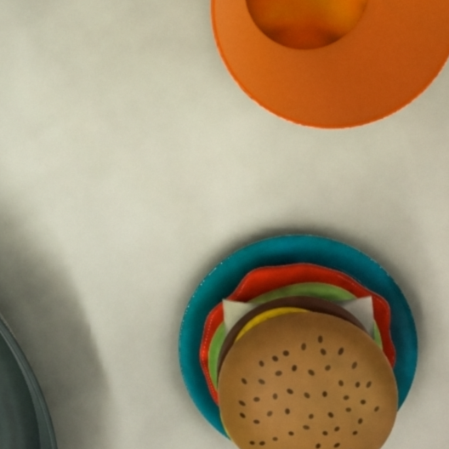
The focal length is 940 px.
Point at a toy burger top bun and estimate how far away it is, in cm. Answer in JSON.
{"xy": [309, 402], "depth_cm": 33.4}
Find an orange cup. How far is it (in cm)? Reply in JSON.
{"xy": [296, 19], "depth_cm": 37.0}
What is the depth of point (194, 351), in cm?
39.6
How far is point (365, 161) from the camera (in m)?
0.385
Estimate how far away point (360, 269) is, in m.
0.386
